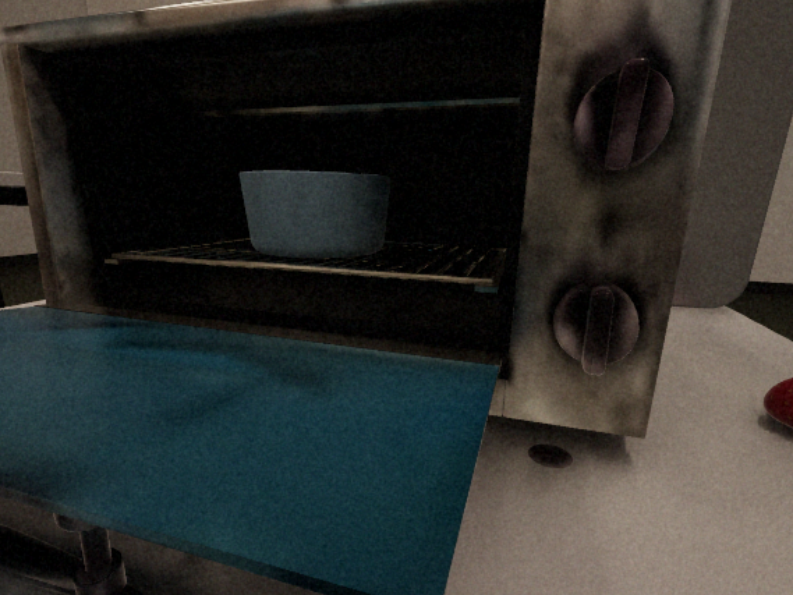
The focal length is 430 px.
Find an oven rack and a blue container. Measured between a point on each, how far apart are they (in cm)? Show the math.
Oven rack: pixel (172, 254), depth ~ 31.2 cm
Blue container: pixel (337, 225), depth ~ 28.5 cm
Gap across the image ~ 12.6 cm
Depth gap = 31.2 - 28.5 = 2.7 cm
Straight-line distance = sqrt(gap across the image**2 + depth gap**2) = sqrt(12.6**2 + 2.7**2) = 12.9 cm
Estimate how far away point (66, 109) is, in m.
0.274
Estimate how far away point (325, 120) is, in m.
0.422
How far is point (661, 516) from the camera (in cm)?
16.7
